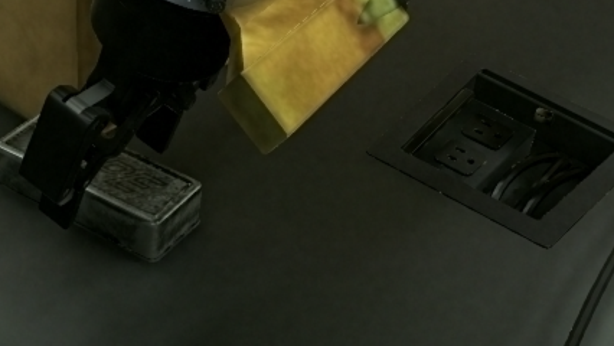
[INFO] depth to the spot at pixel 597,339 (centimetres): 61
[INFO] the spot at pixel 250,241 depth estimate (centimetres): 64
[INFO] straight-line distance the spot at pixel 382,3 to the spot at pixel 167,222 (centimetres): 18
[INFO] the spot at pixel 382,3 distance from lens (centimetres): 55
